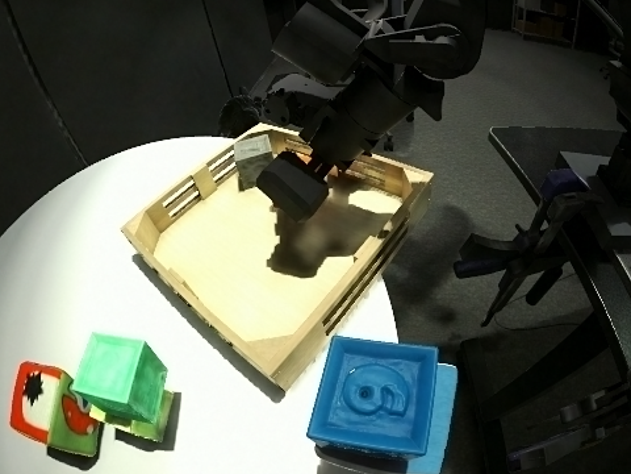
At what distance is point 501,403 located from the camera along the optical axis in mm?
598

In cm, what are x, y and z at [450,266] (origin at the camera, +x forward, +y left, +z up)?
(118.1, -53.5, -11.7)

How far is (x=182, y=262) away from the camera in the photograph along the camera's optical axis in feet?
1.26

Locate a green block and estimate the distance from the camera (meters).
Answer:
(125, 361), 0.196 meters

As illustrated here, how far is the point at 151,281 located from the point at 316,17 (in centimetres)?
35.6

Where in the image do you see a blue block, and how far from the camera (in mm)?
[388,410], 128 mm

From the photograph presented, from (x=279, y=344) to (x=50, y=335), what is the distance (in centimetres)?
37.3

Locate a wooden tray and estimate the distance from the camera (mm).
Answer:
(228, 233), 405 mm

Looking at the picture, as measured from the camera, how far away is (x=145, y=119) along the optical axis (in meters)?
1.33

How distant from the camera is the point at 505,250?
325 millimetres

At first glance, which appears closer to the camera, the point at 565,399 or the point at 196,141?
the point at 196,141

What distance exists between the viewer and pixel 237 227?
16.17 inches

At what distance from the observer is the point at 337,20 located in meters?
0.21

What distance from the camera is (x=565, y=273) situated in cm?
104.5

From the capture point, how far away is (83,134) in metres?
0.96

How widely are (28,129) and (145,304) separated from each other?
3.065 feet

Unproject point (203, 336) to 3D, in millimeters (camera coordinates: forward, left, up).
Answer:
(314, 120, -106)

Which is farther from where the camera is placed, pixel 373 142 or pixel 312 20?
pixel 373 142

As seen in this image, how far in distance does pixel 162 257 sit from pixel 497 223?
136.9 centimetres

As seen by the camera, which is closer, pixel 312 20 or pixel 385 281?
pixel 312 20
